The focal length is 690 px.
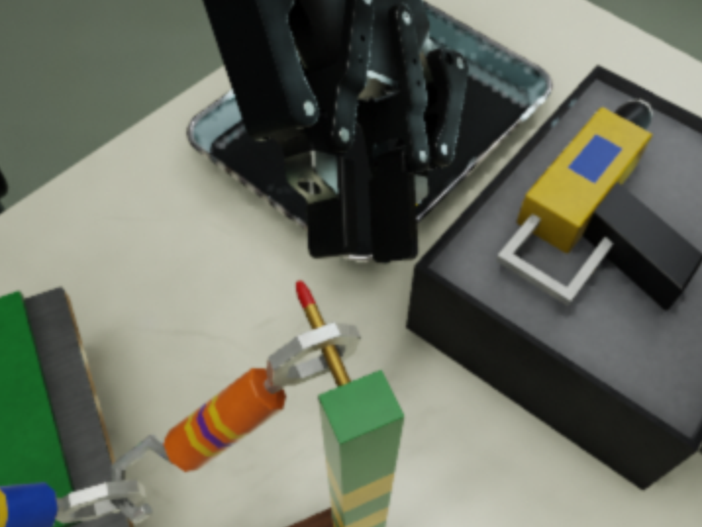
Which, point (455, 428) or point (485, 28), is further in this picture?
point (485, 28)

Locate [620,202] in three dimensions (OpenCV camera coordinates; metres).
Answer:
(0.150, -0.034, 0.377)

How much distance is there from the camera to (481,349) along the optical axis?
1.279 ft

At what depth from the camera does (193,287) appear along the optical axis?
454 mm

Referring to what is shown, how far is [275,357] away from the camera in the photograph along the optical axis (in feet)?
0.69

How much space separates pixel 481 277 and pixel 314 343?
0.640 ft

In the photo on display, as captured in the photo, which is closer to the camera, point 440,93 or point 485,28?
point 440,93

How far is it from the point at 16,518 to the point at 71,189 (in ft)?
1.04

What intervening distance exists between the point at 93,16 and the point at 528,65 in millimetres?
1454

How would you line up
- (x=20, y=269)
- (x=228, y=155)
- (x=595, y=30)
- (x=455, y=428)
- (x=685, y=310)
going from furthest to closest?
(x=595, y=30) → (x=228, y=155) → (x=20, y=269) → (x=455, y=428) → (x=685, y=310)

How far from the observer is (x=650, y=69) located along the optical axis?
0.57 m

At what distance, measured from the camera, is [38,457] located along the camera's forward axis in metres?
0.32

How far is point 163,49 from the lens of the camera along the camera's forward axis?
1654 millimetres

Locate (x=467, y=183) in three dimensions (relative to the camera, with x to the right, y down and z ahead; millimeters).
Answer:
(86, -58, 502)

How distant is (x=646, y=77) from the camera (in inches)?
22.23

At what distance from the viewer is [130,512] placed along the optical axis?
0.814ft

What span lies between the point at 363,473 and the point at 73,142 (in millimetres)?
1438
